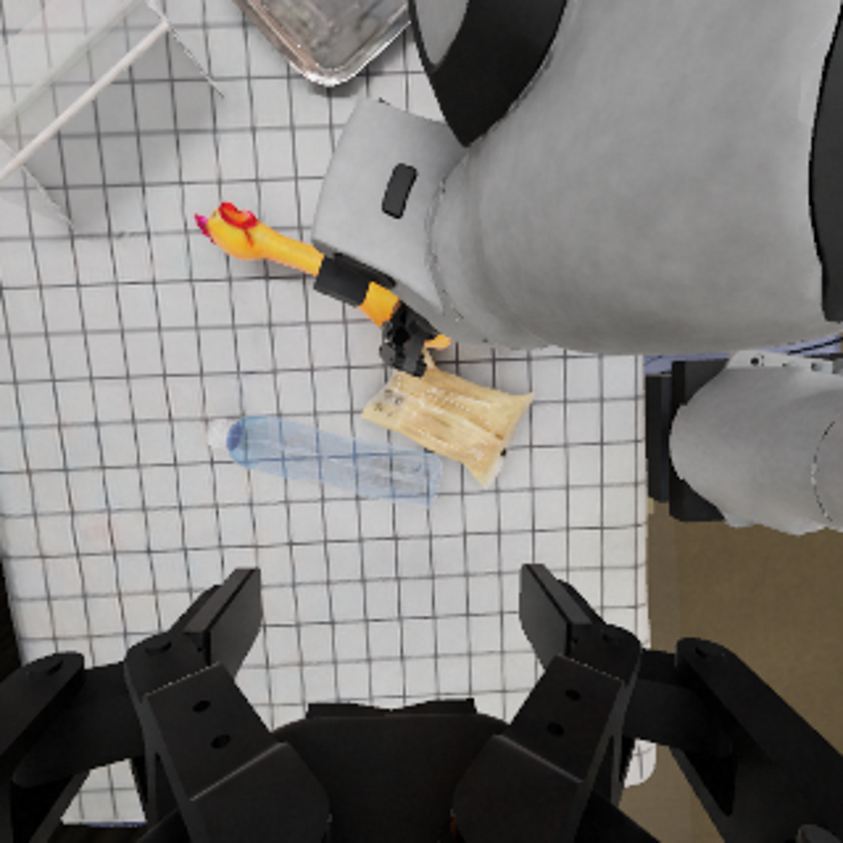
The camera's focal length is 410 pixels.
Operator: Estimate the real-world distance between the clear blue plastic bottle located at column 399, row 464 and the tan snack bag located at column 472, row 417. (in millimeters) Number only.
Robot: 87
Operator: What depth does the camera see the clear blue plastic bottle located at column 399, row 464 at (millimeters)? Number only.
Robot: 395
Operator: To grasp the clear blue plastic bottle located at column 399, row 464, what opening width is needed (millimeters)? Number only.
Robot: 48
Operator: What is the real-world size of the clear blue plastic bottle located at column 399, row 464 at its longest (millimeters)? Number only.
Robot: 206
